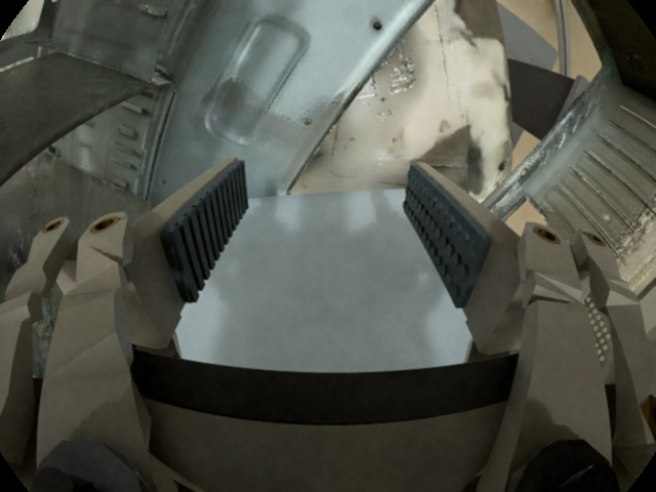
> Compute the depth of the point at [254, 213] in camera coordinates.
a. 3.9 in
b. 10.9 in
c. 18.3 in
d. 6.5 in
d
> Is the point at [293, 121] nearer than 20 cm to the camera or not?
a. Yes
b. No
a
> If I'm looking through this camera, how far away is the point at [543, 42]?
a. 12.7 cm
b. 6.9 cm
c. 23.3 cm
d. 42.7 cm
d
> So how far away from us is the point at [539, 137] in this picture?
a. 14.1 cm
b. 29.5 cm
b
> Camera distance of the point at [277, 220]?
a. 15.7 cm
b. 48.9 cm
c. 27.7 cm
a
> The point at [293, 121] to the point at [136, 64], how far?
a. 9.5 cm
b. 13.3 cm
a
